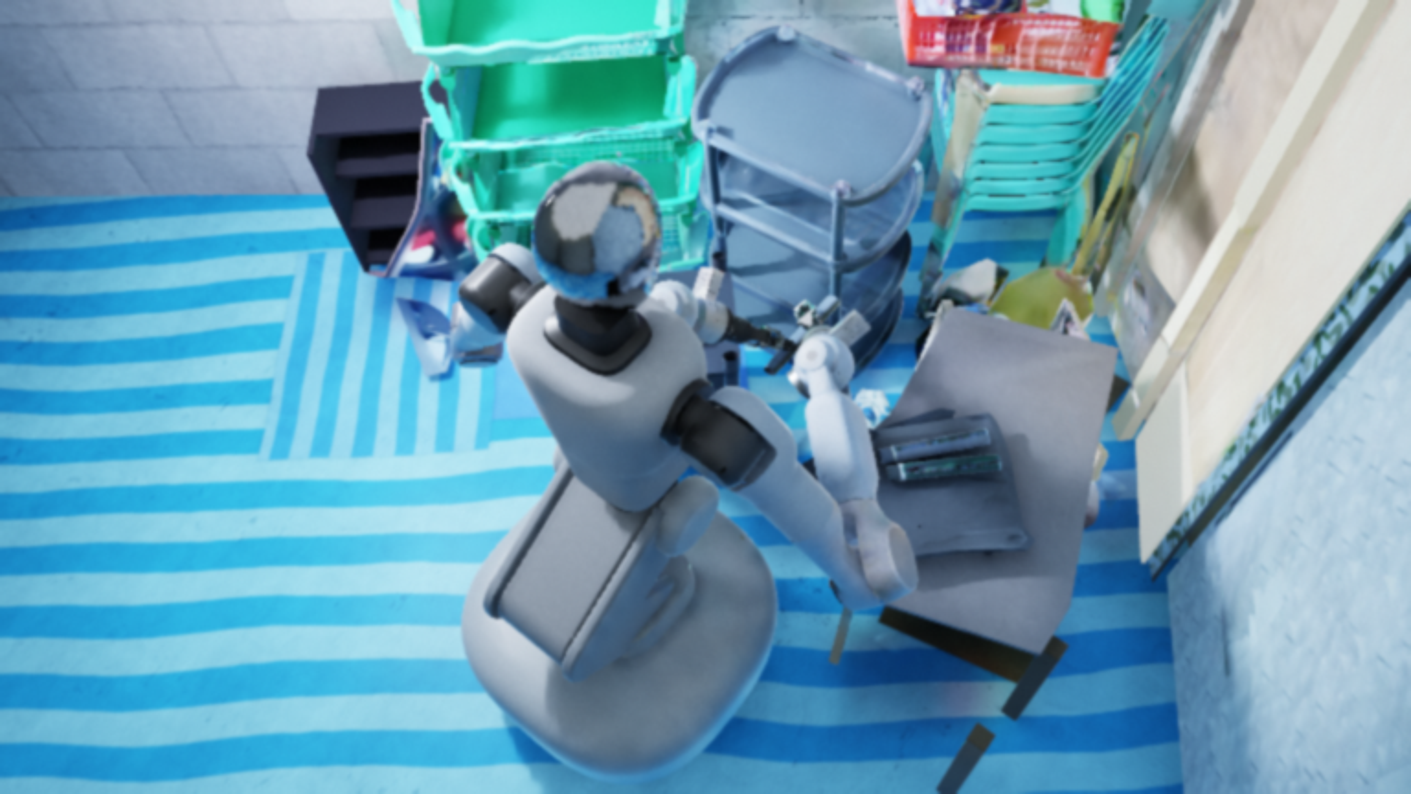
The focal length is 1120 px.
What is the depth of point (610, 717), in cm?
202.9
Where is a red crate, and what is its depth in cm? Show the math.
Position in the image: (1011, 48)
Endpoints: (900, 29), (1120, 44)
Apparent span = √((1120 − 900)² + (44 − 29)²) = 221 px
Actual span ≈ 41.1 cm
Depth = focal length × actual span ÷ apparent span = 1120 × 41.1 ÷ 221 = 208.3 cm
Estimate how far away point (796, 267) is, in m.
2.574
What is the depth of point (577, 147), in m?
2.732
